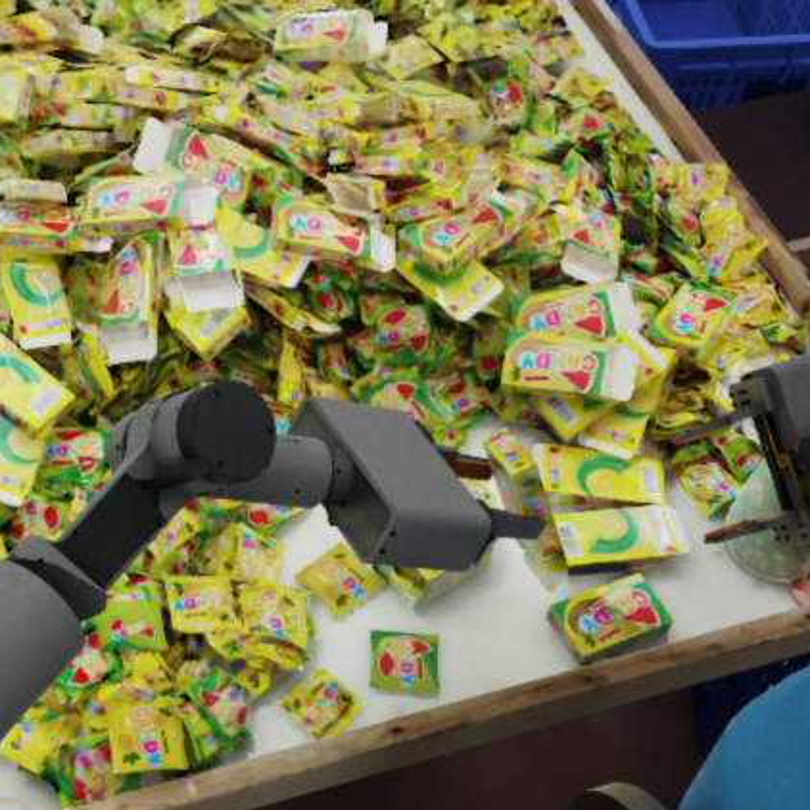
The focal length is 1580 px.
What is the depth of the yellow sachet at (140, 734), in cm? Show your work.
True size ≈ 5.8 cm
Endpoints: (109, 737), (182, 732)
Size in the image = √((182 − 109)² + (737 − 732)²) = 73 px
Distance = focal length × true size ÷ size in the image = 1580 × 5.8 ÷ 73 = 125.5 cm
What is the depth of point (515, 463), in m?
1.101
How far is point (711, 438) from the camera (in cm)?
149.3
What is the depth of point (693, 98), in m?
2.402
